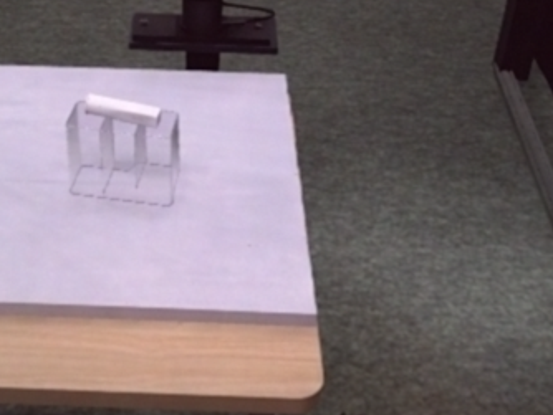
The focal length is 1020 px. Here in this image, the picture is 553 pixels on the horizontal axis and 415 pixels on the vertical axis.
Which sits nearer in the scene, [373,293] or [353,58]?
[373,293]

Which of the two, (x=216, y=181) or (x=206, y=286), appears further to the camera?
(x=216, y=181)

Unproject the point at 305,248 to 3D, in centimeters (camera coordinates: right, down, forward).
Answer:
(3.3, 4.7, 118.1)

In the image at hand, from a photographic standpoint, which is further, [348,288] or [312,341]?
[348,288]

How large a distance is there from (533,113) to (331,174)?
615mm

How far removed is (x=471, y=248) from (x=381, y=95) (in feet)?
2.022

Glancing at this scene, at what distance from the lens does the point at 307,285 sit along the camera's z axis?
1133 mm

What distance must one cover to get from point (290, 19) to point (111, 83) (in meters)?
1.590

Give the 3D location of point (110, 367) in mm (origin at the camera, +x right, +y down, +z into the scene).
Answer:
(-170, 164, 1039)

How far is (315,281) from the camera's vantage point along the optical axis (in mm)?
2066

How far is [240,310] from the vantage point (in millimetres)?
1093

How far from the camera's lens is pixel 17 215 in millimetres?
1187

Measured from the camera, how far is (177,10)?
295.1 centimetres

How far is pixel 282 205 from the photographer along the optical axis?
1.242 metres

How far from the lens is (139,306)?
108.4 centimetres

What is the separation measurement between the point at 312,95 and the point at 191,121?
4.222 ft

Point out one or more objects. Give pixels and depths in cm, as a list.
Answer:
- white tube bottle (133, 113): 116.6 cm
- clear plastic divided organizer (103, 162): 119.0 cm

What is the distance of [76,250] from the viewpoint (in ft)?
3.762
